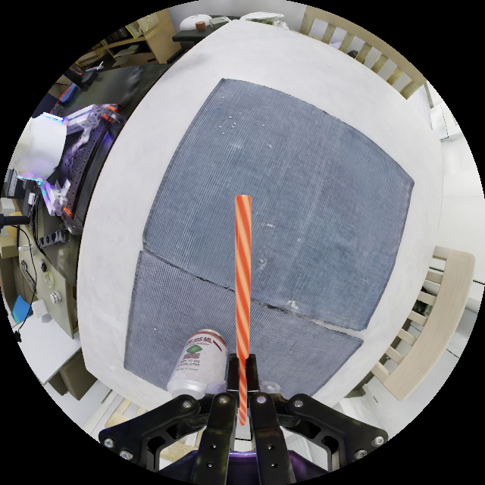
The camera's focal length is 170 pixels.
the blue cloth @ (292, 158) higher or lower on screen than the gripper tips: Higher
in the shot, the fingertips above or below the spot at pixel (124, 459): Above
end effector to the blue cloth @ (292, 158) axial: 5.2in
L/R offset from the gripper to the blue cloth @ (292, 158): Right: 2.9in
